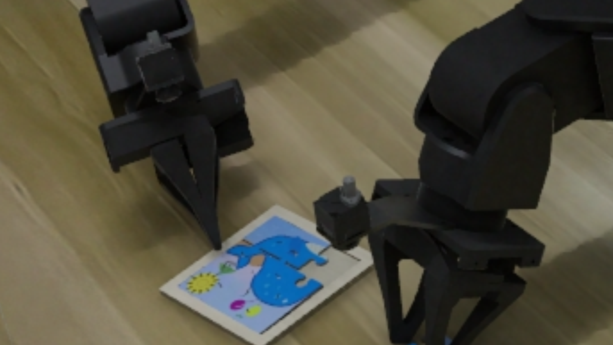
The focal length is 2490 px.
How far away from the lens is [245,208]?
5.750 feet

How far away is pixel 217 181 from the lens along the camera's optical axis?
1.740 meters

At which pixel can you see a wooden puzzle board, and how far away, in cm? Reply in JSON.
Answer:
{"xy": [349, 265], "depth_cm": 166.7}

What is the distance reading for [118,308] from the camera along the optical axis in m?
1.693

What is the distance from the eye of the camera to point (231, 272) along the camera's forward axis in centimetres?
168.7

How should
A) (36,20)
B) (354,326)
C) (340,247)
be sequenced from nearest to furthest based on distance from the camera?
(340,247), (354,326), (36,20)

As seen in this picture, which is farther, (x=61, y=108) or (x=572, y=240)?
(x=61, y=108)

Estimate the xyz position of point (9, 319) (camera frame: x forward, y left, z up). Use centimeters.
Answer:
(171.2, 20.4, -10.1)

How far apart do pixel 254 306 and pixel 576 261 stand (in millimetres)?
214

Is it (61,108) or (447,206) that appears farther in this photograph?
(61,108)

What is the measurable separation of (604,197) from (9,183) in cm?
45.6

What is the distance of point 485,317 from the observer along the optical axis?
1541 mm

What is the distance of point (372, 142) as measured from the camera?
178.2 centimetres

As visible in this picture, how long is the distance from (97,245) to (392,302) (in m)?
0.278

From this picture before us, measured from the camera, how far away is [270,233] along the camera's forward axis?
1713 mm

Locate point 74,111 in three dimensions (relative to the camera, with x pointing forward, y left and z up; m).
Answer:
(1.906, 0.178, 0.046)

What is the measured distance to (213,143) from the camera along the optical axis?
1.699m

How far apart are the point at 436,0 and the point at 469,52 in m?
0.417
